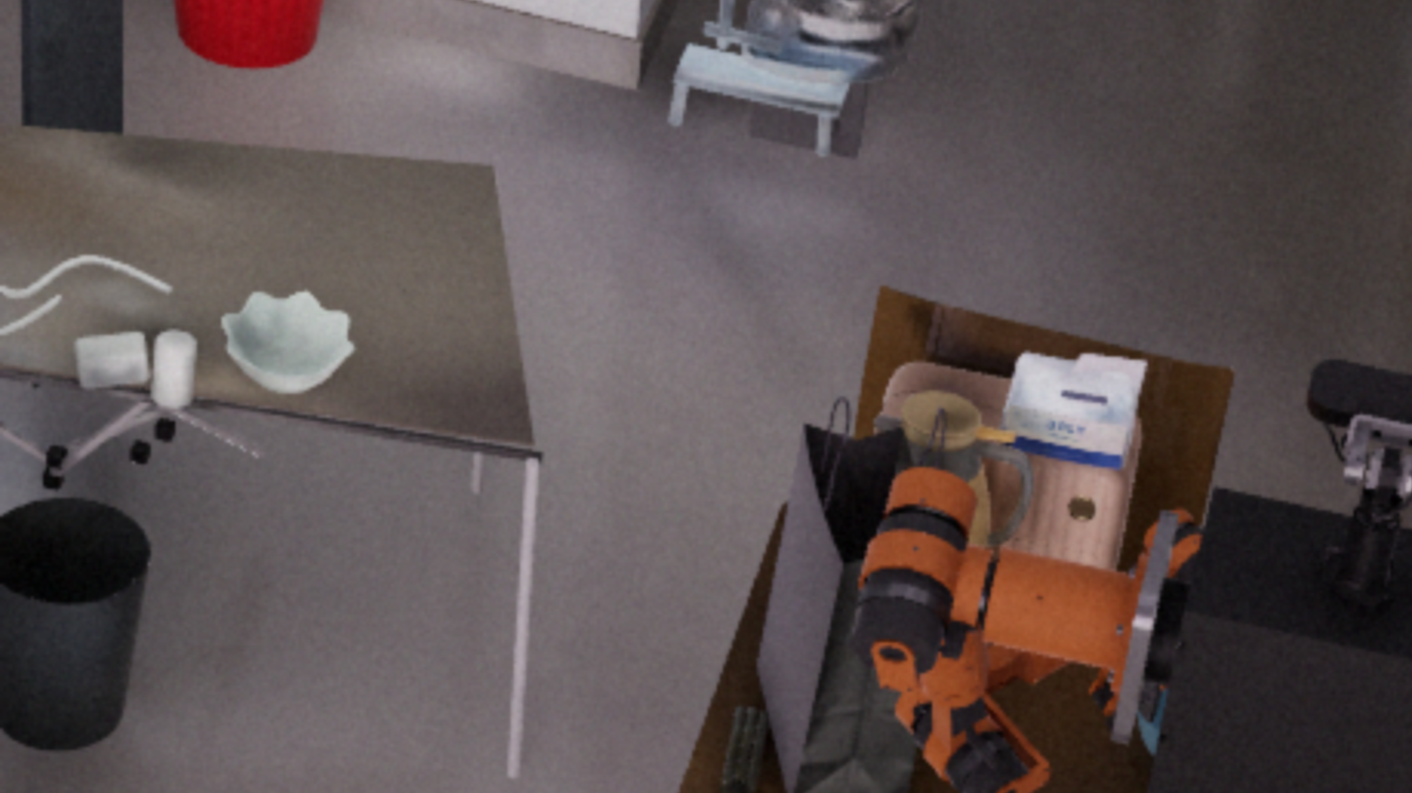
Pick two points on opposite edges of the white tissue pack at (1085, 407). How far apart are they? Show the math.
Physical size: about 13.4 cm
Opposite edges: (1009, 393), (1134, 417)
Size in pixels = sqrt((1134 - 1009)^2 + (417 - 393)^2) = 127 px
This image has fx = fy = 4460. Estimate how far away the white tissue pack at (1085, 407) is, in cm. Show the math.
Depth = focal length * physical size / size in pixels = 4460 * 13.4 / 127 = 470.6 cm
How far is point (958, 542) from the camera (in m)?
3.74
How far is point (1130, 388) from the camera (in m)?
4.66
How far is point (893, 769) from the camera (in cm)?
452.7
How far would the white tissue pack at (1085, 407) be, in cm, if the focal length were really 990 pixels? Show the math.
Depth = focal length * physical size / size in pixels = 990 * 13.4 / 127 = 104.5 cm
